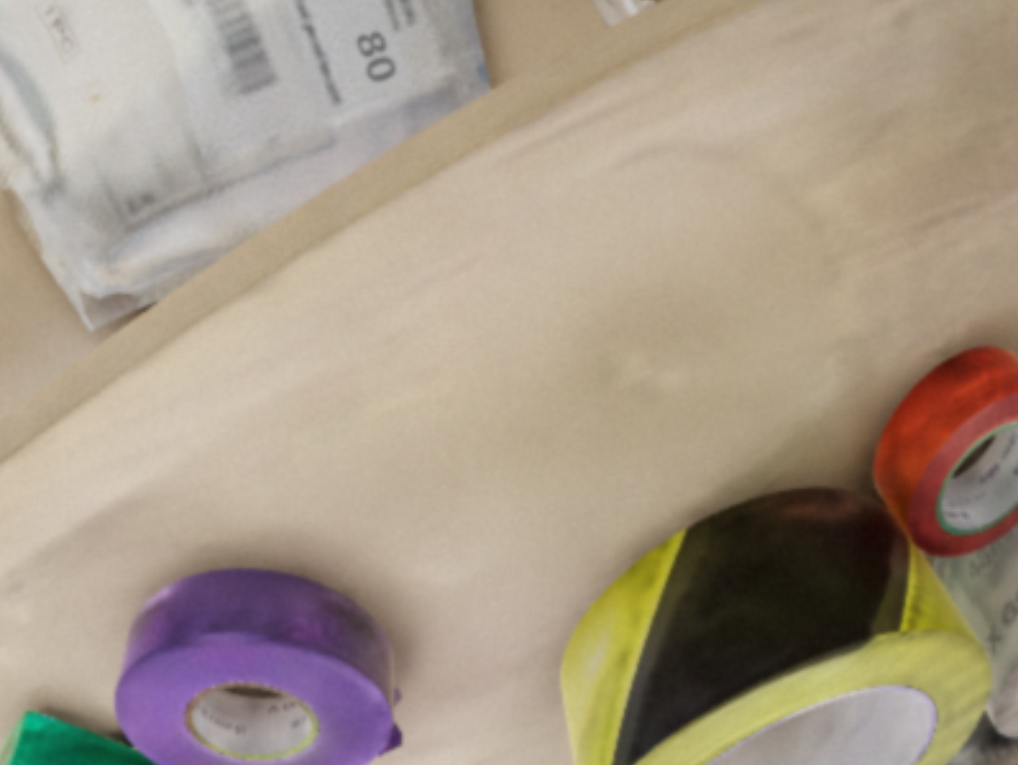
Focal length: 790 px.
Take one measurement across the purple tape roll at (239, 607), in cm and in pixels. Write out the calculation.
Physical size ≈ 6.7 cm
Edge pixels: (118, 680), (393, 680)
Apparent size = 393 − 118 = 275 px
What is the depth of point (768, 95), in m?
0.123
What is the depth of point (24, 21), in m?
0.223
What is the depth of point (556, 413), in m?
0.163
